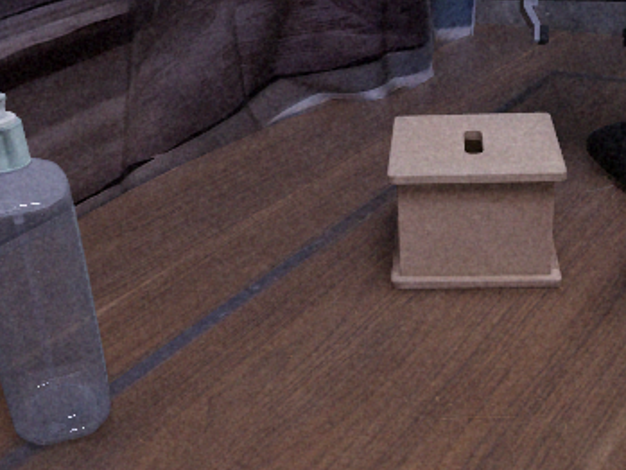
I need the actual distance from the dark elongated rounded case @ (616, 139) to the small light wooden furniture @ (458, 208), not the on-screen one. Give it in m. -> 0.318
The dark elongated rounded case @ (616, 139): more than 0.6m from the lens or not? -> Yes.
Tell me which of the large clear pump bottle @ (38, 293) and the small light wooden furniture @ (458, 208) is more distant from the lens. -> small light wooden furniture
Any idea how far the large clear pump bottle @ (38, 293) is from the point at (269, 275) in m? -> 0.298
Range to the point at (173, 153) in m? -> 1.156
